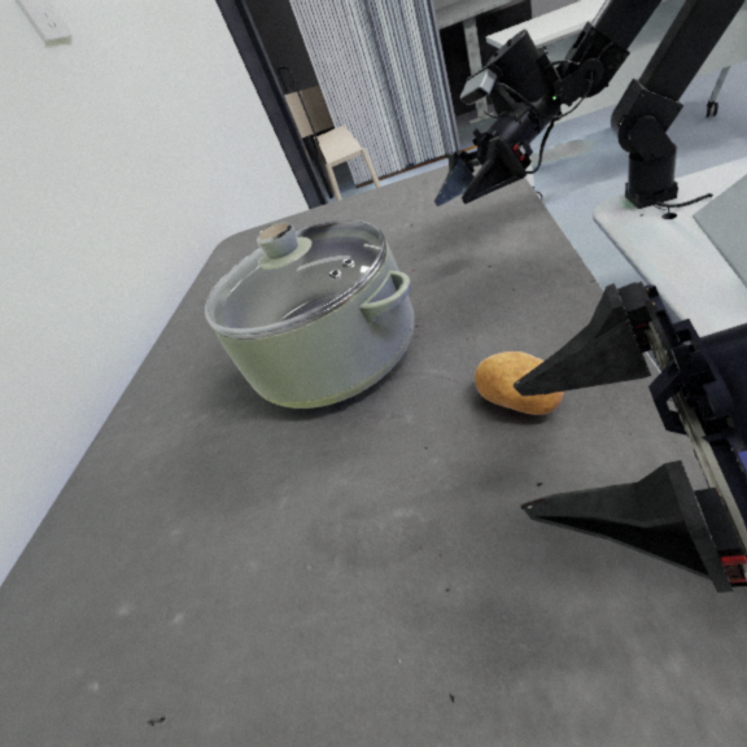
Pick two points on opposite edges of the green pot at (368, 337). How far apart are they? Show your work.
Real span: about 22.3 cm
Opposite edges: (245, 377), (409, 299)
Apparent span = sqrt((409 - 245)^2 + (377 - 299)^2) = 182 px
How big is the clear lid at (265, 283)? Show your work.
Real span: about 23.4 cm
Opposite edges: (204, 314), (377, 228)
Apparent span = sqrt((377 - 204)^2 + (314 - 228)^2) = 193 px
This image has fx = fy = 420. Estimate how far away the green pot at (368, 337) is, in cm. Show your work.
Depth = focal length * real span / apparent span = 420 * 22.3 / 182 = 51.5 cm
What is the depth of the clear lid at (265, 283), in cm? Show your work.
Depth = focal length * real span / apparent span = 420 * 23.4 / 193 = 50.9 cm
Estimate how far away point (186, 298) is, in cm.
93.1
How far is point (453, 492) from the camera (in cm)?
40.9
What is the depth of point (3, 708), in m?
0.39
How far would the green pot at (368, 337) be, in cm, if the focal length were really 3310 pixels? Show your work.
Depth = focal length * real span / apparent span = 3310 * 22.3 / 182 = 405.6 cm
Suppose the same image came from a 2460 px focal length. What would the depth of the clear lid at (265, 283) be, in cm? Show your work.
Depth = focal length * real span / apparent span = 2460 * 23.4 / 193 = 298.3 cm
